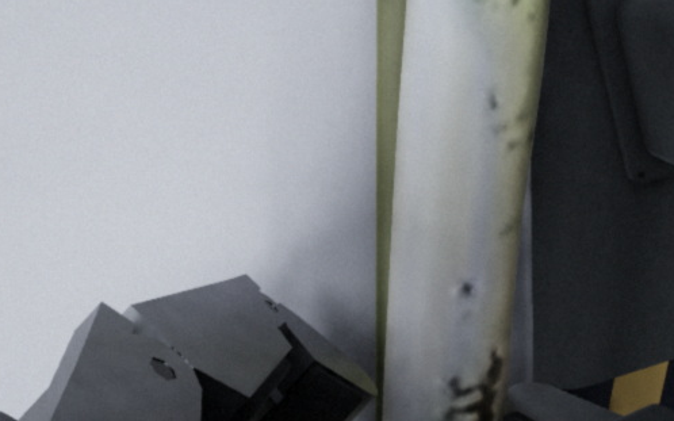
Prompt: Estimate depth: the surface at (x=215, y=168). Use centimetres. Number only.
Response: 15.6

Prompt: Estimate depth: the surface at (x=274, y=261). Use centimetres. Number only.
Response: 16.3

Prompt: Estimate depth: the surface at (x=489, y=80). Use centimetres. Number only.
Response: 11.8

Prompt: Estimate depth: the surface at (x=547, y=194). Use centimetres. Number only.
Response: 54.2

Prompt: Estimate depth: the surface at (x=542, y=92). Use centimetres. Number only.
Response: 51.6

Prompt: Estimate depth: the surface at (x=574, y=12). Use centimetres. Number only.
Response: 49.5

